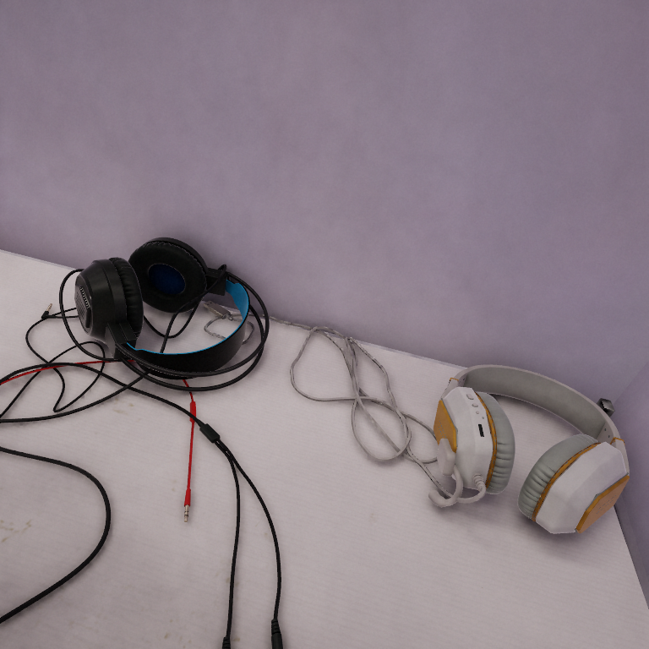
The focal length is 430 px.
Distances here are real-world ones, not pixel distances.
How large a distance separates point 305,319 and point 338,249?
12.3 centimetres

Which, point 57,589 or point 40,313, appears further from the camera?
point 40,313

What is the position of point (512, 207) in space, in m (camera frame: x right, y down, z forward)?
(0.199, -0.124, 0.453)

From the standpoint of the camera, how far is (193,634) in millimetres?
300

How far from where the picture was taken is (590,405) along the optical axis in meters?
0.48

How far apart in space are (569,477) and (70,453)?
44.2 cm

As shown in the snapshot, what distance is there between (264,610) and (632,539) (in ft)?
1.18

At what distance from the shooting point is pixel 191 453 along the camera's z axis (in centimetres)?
41.2

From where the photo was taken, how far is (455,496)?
0.38m

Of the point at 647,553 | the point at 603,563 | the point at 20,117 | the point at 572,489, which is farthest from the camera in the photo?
the point at 20,117

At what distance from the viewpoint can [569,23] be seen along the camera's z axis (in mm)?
353

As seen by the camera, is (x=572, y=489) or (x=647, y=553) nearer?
(x=572, y=489)

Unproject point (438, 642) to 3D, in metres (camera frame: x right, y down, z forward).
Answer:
(0.084, 0.234, 0.315)

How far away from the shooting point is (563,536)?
397 millimetres

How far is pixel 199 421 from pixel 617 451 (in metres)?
0.40

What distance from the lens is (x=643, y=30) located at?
34.8 centimetres

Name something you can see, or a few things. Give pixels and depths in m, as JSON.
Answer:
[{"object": "white headphones", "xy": [470, 425], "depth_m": 0.378}]

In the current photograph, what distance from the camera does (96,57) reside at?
18.01 inches
